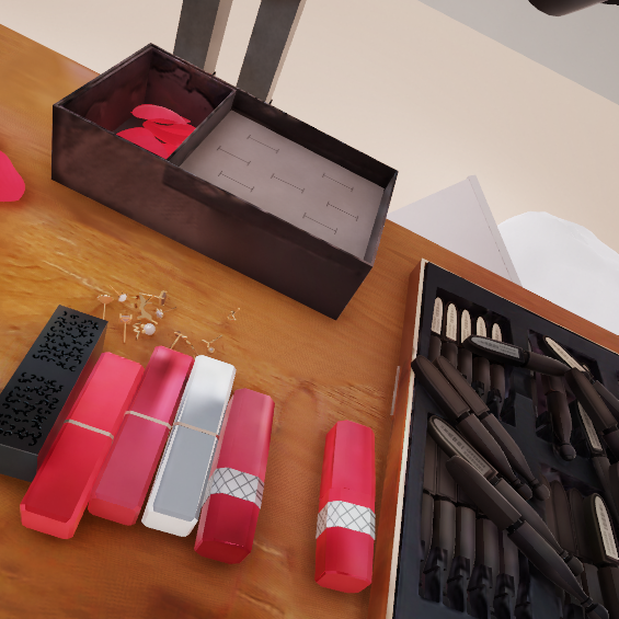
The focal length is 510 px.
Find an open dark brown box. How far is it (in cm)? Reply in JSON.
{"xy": [199, 224], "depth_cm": 29.9}
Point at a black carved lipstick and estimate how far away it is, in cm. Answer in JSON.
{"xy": [58, 346], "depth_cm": 21.6}
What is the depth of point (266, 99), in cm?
71.7
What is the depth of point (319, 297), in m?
0.31
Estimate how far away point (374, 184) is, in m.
0.37
